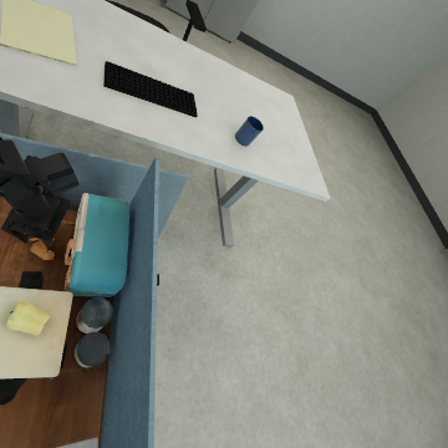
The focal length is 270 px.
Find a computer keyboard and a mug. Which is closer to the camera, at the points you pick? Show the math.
Computer keyboard: pixel (131, 86), depth ~ 97.0 cm
Mug: pixel (244, 135), depth ~ 110.2 cm
Compare the depths: 97.0 < 110.2
Closer to the camera: computer keyboard
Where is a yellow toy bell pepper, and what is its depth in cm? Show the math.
Position in the image: (35, 317)
Opposite edges: (11, 311), (42, 328)
Apparent span = sqrt((42 - 11)**2 + (328 - 311)**2) = 35 px
Actual span ~ 5.7 cm
Depth = focal length * actual span / apparent span = 270 * 5.7 / 35 = 44.0 cm
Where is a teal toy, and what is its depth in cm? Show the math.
Position in the image: (103, 242)
Opposite edges: (94, 295), (99, 195)
Apparent span = sqrt((99 - 94)**2 + (295 - 195)**2) = 100 px
Actual span ~ 22.2 cm
Depth = focal length * actual span / apparent span = 270 * 22.2 / 100 = 59.9 cm
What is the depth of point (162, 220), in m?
0.891
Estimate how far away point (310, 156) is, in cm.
138.4
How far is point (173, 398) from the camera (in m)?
1.240
